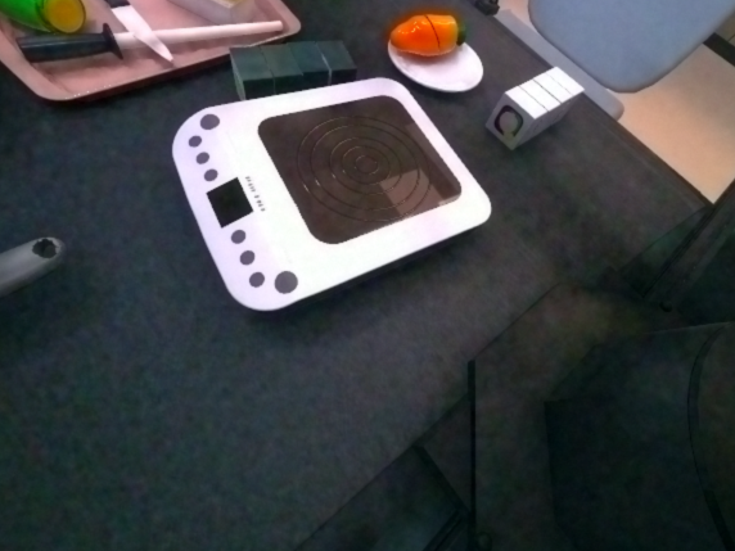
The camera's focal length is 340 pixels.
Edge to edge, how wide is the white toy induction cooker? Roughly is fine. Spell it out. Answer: eighteen centimetres
